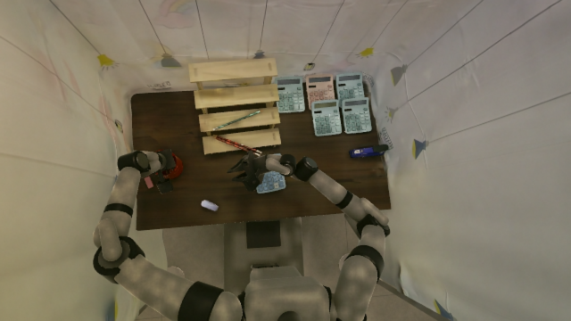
width check, the mint green calculator at column 357, row 110 vs 0.2 metres: is it wider
Answer yes or no.
No

Depth of the light wooden tiered shelf at column 218, row 69 from the viewer? Answer in a sentence.
The distance from the camera to the light wooden tiered shelf at column 218, row 69 is 1.01 metres.

